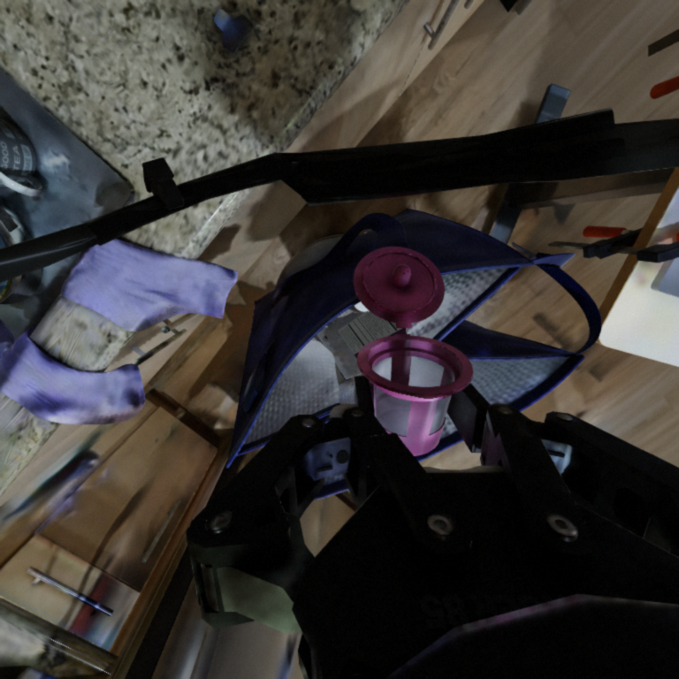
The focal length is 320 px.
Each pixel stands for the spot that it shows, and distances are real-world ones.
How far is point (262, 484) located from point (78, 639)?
0.962m

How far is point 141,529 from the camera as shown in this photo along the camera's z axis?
0.931 meters

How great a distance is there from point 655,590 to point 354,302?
20.6 cm

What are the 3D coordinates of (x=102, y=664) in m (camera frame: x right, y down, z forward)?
(-0.485, 0.666, 0.658)

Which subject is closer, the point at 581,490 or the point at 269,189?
the point at 581,490

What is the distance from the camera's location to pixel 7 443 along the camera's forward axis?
477 millimetres

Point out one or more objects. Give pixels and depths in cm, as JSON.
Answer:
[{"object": "rubber glove", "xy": [63, 397], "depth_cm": 44.7}]

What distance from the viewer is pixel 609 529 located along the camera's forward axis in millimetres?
74

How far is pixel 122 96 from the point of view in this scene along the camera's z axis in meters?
0.344

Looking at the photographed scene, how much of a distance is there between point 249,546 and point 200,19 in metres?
0.464

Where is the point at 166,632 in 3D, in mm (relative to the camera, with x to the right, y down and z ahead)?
(-420, 712, 780)

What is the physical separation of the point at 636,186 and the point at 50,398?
1.088m

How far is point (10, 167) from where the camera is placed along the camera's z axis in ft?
1.478

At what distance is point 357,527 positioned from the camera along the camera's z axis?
75 millimetres

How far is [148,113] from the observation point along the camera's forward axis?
0.349 metres

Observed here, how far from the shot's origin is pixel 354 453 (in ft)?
0.385

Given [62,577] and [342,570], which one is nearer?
[342,570]

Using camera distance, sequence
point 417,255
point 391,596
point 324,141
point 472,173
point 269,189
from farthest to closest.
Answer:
1. point 324,141
2. point 269,189
3. point 417,255
4. point 472,173
5. point 391,596
